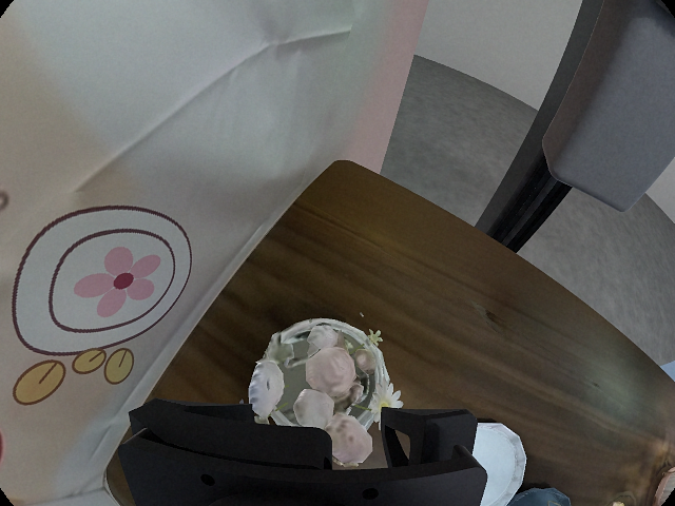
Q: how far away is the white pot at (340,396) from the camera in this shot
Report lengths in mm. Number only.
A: 164
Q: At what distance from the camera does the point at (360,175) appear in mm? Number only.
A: 403
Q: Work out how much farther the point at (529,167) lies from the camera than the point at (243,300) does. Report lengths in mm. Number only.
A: 113
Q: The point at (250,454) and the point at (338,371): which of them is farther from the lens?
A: point at (338,371)
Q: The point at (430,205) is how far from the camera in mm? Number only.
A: 375
